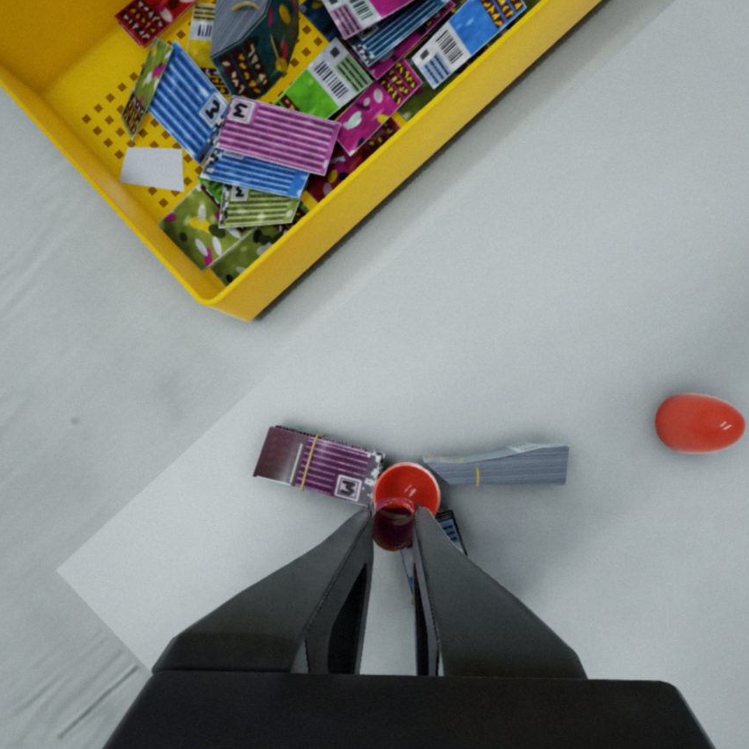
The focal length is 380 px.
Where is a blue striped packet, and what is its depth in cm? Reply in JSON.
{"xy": [185, 106], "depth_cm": 16.8}
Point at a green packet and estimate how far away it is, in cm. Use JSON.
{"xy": [148, 78], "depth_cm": 16.8}
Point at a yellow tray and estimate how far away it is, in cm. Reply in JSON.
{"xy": [30, 25], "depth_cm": 15.4}
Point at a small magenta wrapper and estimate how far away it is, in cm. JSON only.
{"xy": [387, 533], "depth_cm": 13.2}
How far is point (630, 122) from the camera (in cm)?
17.9
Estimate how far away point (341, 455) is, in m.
0.160
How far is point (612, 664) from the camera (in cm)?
17.1
